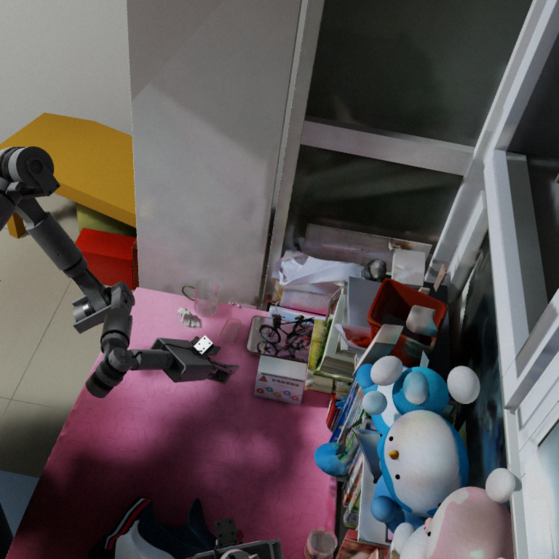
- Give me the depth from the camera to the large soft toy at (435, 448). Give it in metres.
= 1.03
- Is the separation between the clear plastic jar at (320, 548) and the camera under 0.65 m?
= no
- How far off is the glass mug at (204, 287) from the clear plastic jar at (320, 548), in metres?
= 0.71
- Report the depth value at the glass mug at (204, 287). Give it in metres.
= 1.74
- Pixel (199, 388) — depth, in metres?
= 1.59
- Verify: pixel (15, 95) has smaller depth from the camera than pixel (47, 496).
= no
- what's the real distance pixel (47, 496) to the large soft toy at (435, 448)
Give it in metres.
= 0.80
